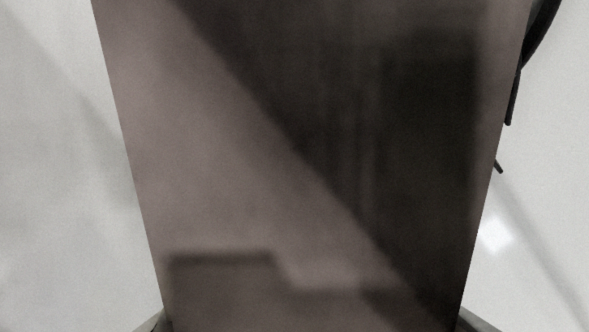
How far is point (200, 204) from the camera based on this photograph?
0.111m

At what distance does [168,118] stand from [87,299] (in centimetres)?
19.8

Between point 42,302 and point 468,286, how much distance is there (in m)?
0.196

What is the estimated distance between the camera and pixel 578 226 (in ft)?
0.842

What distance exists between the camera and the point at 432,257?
0.120 meters

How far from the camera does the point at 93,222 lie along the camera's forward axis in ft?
0.817

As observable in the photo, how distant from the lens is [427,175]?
10.9 cm

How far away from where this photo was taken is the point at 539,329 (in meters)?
0.289

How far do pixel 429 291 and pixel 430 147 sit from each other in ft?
0.119

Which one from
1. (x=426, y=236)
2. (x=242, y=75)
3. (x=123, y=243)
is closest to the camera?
(x=242, y=75)

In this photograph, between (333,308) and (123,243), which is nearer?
(333,308)

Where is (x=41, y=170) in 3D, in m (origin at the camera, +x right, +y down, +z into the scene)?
(-0.100, 0.002, 0.235)

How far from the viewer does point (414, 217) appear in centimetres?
11.4

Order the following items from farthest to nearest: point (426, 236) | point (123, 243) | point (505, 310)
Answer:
point (505, 310)
point (123, 243)
point (426, 236)

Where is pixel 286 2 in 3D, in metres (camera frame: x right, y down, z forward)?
(-0.001, -0.025, 0.090)

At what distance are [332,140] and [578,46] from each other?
15.1cm

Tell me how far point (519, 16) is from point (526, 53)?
122 mm

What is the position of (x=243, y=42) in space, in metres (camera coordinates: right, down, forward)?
(-0.008, -0.019, 0.094)

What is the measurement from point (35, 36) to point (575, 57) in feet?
0.633

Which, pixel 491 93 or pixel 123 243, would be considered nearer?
pixel 491 93

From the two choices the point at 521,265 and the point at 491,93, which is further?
the point at 521,265

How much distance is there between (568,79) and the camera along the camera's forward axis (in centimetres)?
22.1

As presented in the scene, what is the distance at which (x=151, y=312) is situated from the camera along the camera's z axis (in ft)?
0.908
